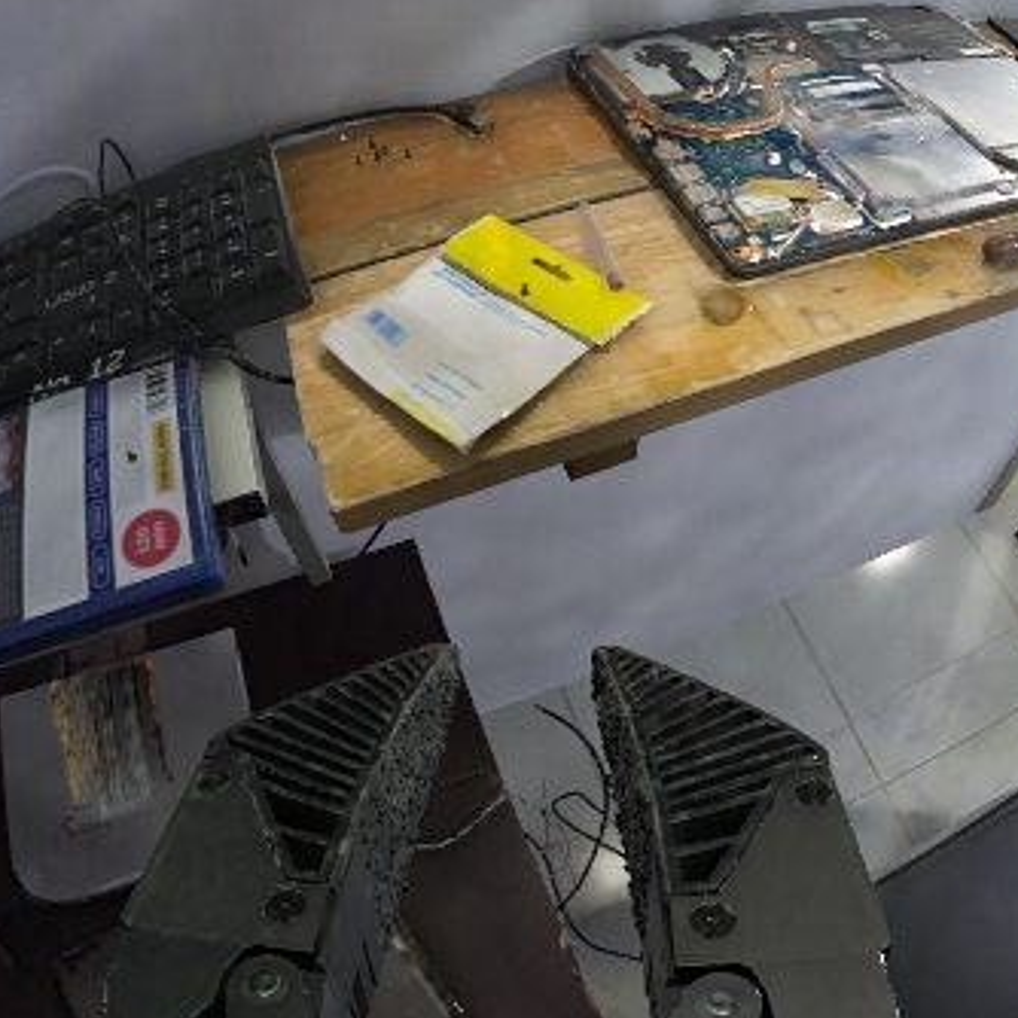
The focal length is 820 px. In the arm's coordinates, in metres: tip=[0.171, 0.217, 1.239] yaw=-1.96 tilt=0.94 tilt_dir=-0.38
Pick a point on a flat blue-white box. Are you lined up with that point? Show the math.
Flat blue-white box: at (50, 495)
Going straight down, the gripper lands at: (577, 926)
Error right in the image ≈ -0.229 m
Error up in the image ≈ 0.117 m
Image right, in the arm's axes = (cos(yaw), sin(yaw)) = (cos(-1.96), sin(-1.96)) = (-0.379, -0.925)
Image up, in the arm's axes = (-sin(yaw), cos(yaw)) = (0.925, -0.379)
Move = error right * image right + error up * image up = -0.229 * (-0.379, -0.925) + 0.117 * (0.925, -0.379) = (0.195, 0.167) m
New position = tip + move = (0.171, 0.217) + (0.195, 0.167) = (0.366, 0.384) m
Distance to move = sqrt(0.195^2 + 0.167^2) = 0.257 m
Lined up (within 0.02 m)? 0.257 >= 0.02, so no
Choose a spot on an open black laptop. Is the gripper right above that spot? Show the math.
Open black laptop: at (748, 83)
Going straight down, the gripper lands at: (577, 926)
Error right in the image ≈ 0.116 m
Error up in the image ≈ 0.400 m
Image right, in the arm's axes = (cos(yaw), sin(yaw)) = (cos(-1.96), sin(-1.96)) = (-0.379, -0.925)
Image up, in the arm's axes = (-sin(yaw), cos(yaw)) = (0.925, -0.379)
Move = error right * image right + error up * image up = 0.116 * (-0.379, -0.925) + 0.400 * (0.925, -0.379) = (0.326, -0.259) m
New position = tip + move = (0.171, 0.217) + (0.326, -0.259) = (0.497, -0.042) m
Distance to move = sqrt(0.326^2 + (-0.259)^2) = 0.416 m
Lined up (within 0.02 m)? 0.416 >= 0.02, so no
